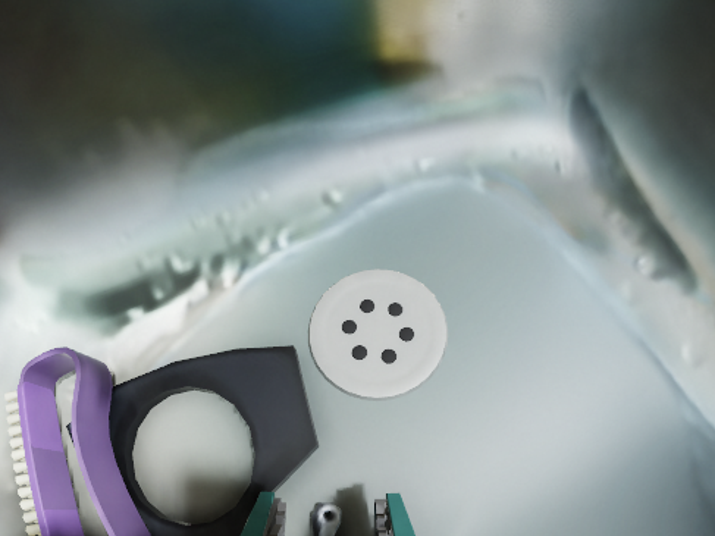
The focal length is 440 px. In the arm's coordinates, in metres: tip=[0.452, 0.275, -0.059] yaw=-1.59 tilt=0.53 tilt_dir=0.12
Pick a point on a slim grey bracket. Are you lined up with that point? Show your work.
Slim grey bracket: pixel (328, 532)
Going straight down, the gripper lands at: (336, 522)
Offset right in the image ≈ -0.002 m
Offset up in the image ≈ -0.004 m
Image right, in the arm's axes = (cos(yaw), sin(yaw)) = (cos(-1.59), sin(-1.59)) = (-0.019, -1.000)
Image up, in the arm's axes = (-sin(yaw), cos(yaw)) = (1.000, -0.019)
Move = offset right × image right + offset up × image up = -0.002 × (-0.019, -1.000) + (-0.004) × (1.000, -0.019) = (-0.004, 0.002) m
Goal = tip + move = (0.452, 0.275) + (-0.004, 0.002) = (0.448, 0.277) m
Length of the move = √((-0.004)² + 0.002²) = 0.004 m
Lined up (within 0.02 m)? 0.004 < 0.02, so yes
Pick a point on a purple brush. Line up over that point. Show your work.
Purple brush: pixel (40, 401)
Going straight down, the gripper lands at: (336, 522)
Offset right in the image ≈ -0.124 m
Offset up in the image ≈ 0.033 m
Image right, in the arm's axes = (cos(yaw), sin(yaw)) = (cos(-1.59), sin(-1.59)) = (-0.019, -1.000)
Image up, in the arm's axes = (-sin(yaw), cos(yaw)) = (1.000, -0.019)
Move = offset right × image right + offset up × image up = -0.124 × (-0.019, -1.000) + 0.033 × (1.000, -0.019) = (0.035, 0.123) m
Goal = tip + move = (0.452, 0.275) + (0.035, 0.123) = (0.487, 0.398) m
Length of the move = √(0.035² + 0.123²) = 0.128 m
Already lined up (within 0.02 m)? 0.128 ≥ 0.02, so no
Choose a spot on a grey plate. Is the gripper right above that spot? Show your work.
Grey plate: pixel (266, 414)
Going straight down, the gripper lands at: (336, 522)
Offset right in the image ≈ -0.025 m
Offset up in the image ≈ 0.038 m
Image right, in the arm's axes = (cos(yaw), sin(yaw)) = (cos(-1.59), sin(-1.59)) = (-0.019, -1.000)
Image up, in the arm's axes = (-sin(yaw), cos(yaw)) = (1.000, -0.019)
Move = offset right × image right + offset up × image up = -0.025 × (-0.019, -1.000) + 0.038 × (1.000, -0.019) = (0.038, 0.024) m
Goal = tip + move = (0.452, 0.275) + (0.038, 0.024) = (0.490, 0.299) m
Length of the move = √(0.038² + 0.024²) = 0.045 m
Lined up (within 0.02 m)? 0.045 ≥ 0.02, so no
